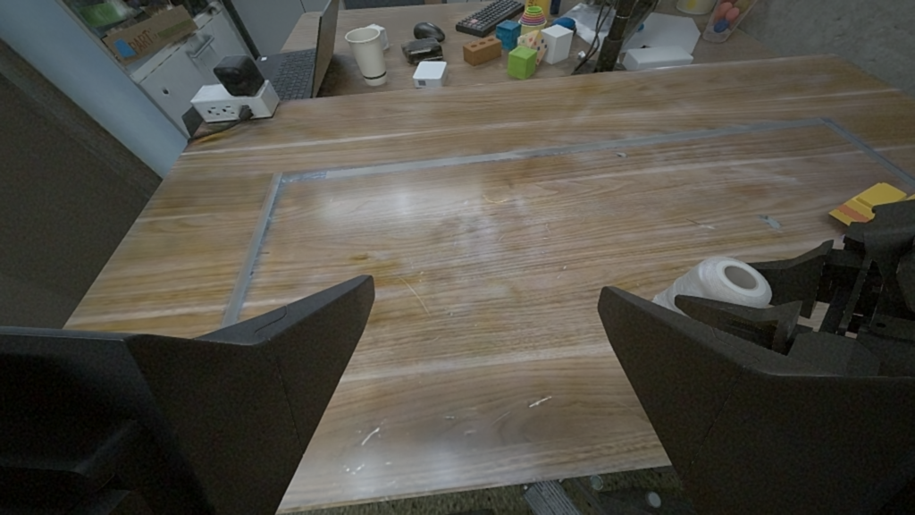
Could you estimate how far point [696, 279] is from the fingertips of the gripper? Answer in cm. 22.4 cm
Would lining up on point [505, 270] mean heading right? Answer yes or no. yes
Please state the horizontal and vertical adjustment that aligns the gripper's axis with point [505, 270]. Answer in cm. right: 4.3 cm, down: 11.4 cm
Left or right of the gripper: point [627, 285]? right
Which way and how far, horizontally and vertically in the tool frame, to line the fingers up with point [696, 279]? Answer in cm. right: 18.1 cm, down: 5.2 cm
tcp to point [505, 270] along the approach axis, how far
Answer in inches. 10.2 in
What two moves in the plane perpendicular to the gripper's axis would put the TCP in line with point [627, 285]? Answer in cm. right: 20.2 cm, down: 12.5 cm
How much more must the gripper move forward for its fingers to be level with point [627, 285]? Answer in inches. 9.6 in
